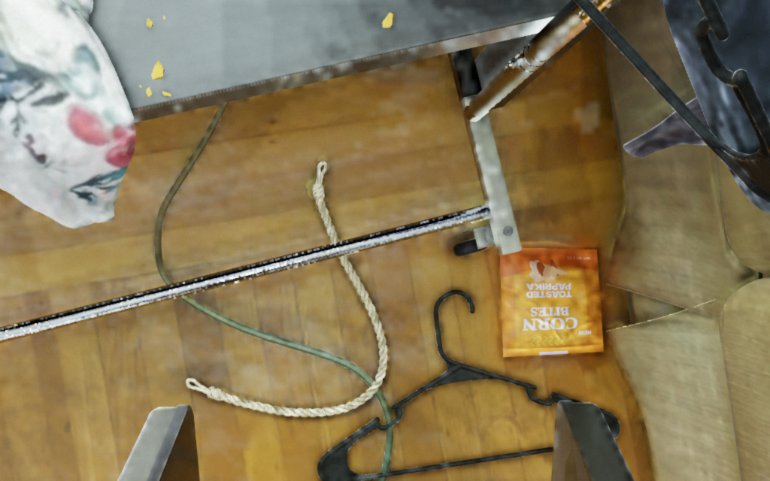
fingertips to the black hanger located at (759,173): 420 millimetres.
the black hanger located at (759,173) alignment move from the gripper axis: Right 221 millimetres, down 51 millimetres.
